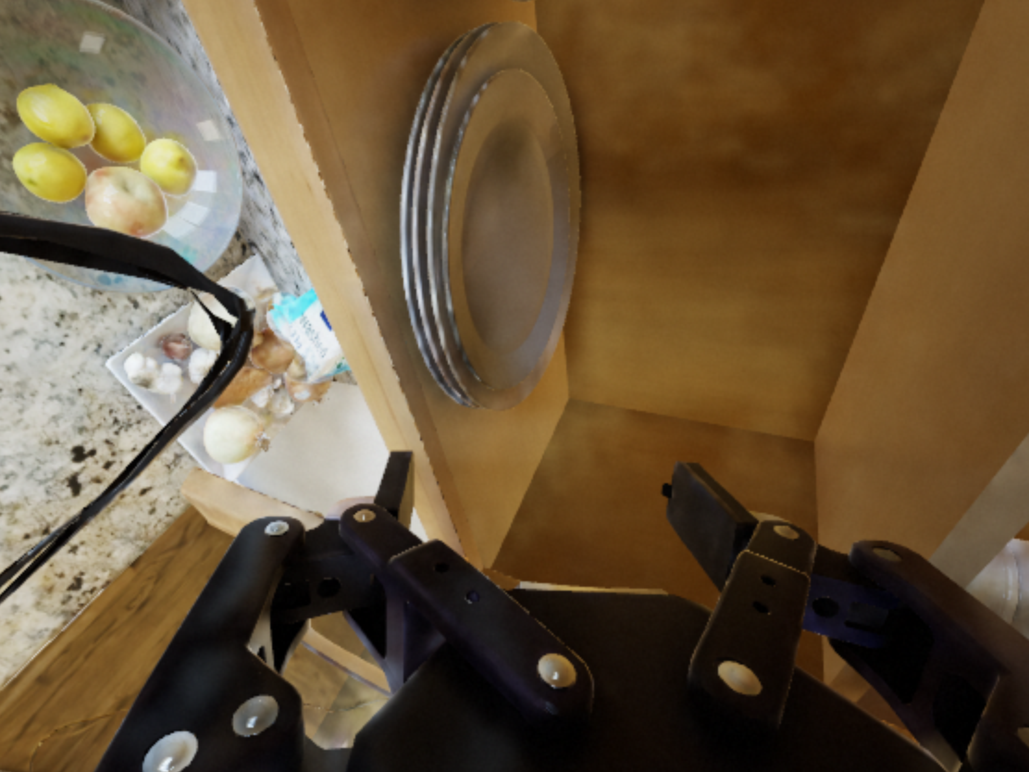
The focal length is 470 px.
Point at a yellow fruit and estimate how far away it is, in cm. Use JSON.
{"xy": [58, 173], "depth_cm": 48.6}
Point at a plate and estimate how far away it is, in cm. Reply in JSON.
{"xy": [489, 191], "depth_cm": 30.2}
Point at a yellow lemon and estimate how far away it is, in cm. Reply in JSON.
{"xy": [124, 132], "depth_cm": 53.0}
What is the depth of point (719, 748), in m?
0.063
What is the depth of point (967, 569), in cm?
23.6
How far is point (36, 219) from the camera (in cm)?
7.5
